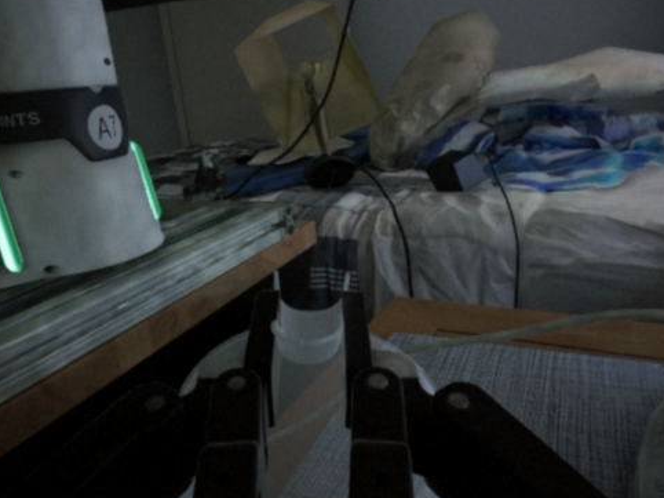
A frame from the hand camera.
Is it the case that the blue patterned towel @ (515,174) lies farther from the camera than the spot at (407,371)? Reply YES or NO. YES
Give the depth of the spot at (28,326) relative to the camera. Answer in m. From the lens, the spot at (28,326) is about 0.36 meters away.
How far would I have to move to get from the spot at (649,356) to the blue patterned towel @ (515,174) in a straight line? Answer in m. The straight-line distance between the spot at (649,356) and the blue patterned towel @ (515,174) is 0.69 meters.
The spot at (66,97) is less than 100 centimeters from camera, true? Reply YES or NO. YES
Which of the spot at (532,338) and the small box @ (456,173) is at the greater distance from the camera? Looking at the spot at (532,338) and the small box @ (456,173), the one further back is the small box @ (456,173).
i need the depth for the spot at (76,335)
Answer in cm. The distance between the lens and the spot at (76,335) is 40 centimeters.
